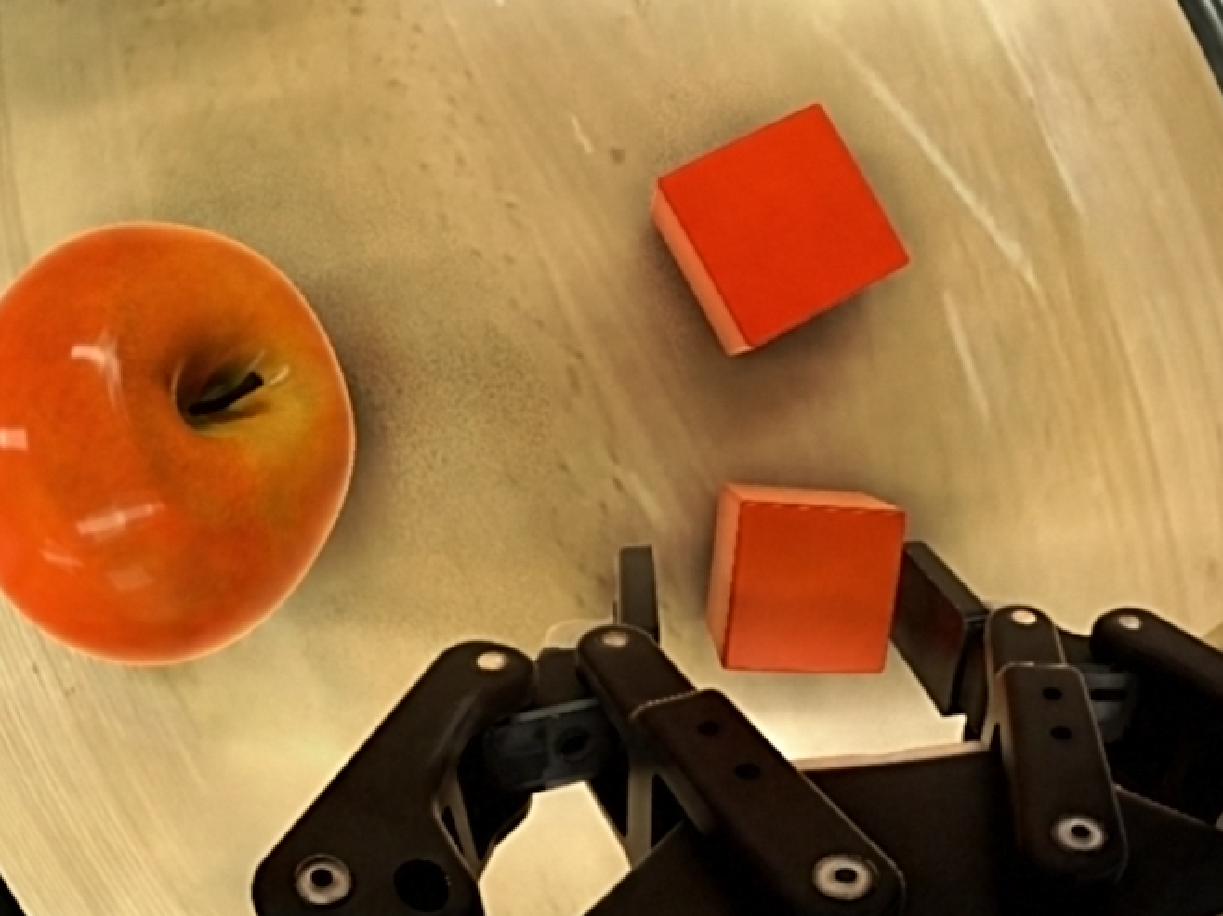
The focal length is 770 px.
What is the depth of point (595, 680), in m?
0.102
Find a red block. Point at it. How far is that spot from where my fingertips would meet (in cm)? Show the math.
Where the fingertips would meet: pixel (770, 581), depth ≈ 16.1 cm
Red block: pixel (742, 238), depth ≈ 13.6 cm
Forward = object depth - fingertip depth = 13.6 - 16.1 = -2.5 cm
Right of the fingertips ≈ -1.0 cm
Down from the fingertips ≈ -6.9 cm
Distance = √(forward² + right² + down²) = √((-2.5)² + (-1.0)² + (-6.9)²) = 7.4 cm
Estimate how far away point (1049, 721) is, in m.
0.077
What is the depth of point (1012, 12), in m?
0.165
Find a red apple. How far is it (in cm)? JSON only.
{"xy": [116, 433], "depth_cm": 9.0}
